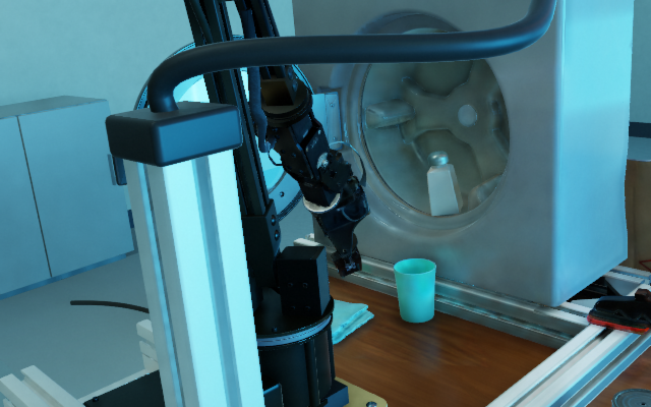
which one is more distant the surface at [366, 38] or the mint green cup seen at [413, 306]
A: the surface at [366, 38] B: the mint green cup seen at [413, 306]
B
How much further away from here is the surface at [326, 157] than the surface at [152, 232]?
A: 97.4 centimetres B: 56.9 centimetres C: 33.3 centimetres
C
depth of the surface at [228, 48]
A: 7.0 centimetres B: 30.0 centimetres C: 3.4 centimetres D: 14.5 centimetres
B
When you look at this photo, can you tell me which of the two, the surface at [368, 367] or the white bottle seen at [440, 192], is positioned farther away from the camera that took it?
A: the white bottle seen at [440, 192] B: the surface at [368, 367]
A
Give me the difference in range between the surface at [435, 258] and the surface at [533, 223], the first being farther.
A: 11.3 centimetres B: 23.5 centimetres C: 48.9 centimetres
A
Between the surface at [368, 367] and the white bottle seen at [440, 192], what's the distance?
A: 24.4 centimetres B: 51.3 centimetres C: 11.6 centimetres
A
